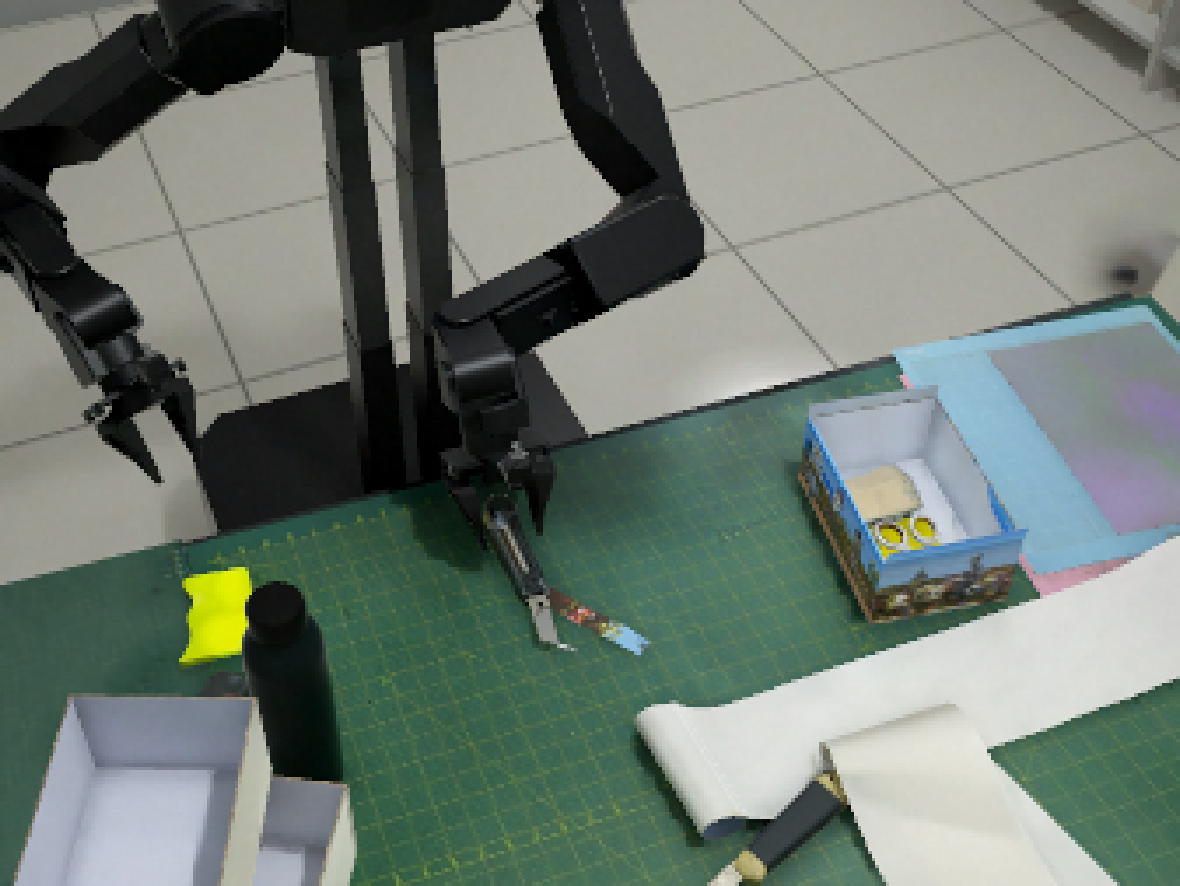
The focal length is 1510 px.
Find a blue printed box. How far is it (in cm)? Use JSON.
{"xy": [908, 439], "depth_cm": 163.9}
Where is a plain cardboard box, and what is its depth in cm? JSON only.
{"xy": [152, 779], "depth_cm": 116.6}
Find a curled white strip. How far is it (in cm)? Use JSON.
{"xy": [982, 856], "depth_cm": 129.7}
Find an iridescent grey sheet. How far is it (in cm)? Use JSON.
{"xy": [1153, 453], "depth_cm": 165.4}
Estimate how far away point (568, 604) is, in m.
1.523
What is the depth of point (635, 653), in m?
1.474
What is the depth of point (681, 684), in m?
1.448
